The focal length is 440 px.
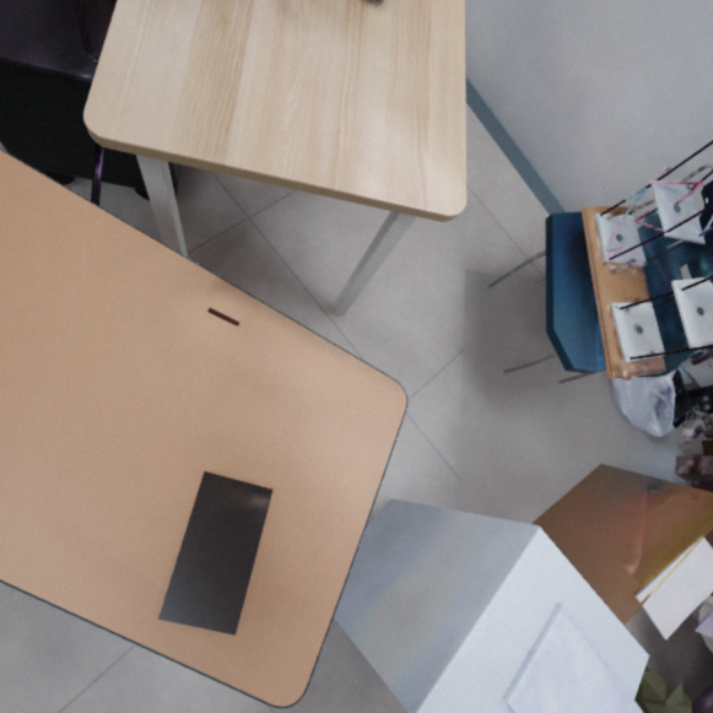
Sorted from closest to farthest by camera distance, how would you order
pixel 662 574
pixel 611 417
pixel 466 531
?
pixel 466 531
pixel 662 574
pixel 611 417

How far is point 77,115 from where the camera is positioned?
1008 mm

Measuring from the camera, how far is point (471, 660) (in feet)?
2.15

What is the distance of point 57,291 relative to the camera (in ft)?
1.78

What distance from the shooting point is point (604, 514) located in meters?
1.41

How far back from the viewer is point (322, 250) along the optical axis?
1.50m

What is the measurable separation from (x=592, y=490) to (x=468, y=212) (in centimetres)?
108.2

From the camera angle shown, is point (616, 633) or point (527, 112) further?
point (527, 112)

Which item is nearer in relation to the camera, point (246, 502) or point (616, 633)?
point (246, 502)

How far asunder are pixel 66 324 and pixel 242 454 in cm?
26.7

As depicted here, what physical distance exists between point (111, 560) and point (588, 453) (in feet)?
5.09

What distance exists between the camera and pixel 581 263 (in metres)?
1.19

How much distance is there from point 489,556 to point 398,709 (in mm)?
789

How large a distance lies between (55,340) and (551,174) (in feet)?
5.81

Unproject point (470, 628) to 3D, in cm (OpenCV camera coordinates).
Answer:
(16.8, 40.2, 66.8)

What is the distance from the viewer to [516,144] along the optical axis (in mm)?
1760

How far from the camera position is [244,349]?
1.955 feet

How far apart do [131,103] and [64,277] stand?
0.29 metres

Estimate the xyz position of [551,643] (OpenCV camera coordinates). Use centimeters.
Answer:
(29.0, 42.6, 67.4)

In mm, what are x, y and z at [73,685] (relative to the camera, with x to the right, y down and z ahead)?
(-671, 777, 1066)

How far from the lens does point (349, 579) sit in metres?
1.12

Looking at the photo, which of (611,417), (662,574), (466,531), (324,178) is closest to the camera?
(324,178)

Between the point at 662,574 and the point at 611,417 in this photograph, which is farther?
the point at 611,417
